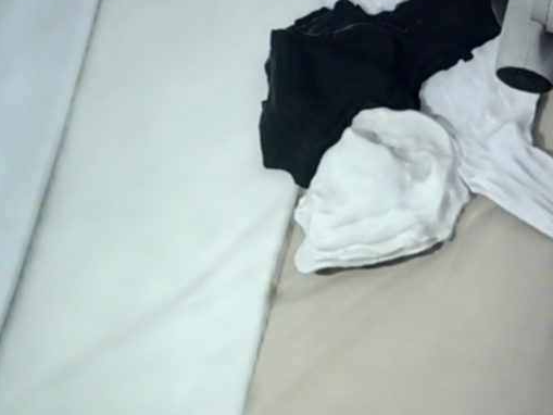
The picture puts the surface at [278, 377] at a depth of 415 cm.
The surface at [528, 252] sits 407 cm from the camera.
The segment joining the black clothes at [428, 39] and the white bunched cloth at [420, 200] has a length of 23 cm.
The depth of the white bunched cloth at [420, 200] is 414 cm.
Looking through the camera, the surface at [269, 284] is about 423 cm away.
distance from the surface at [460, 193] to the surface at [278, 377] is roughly 33 cm
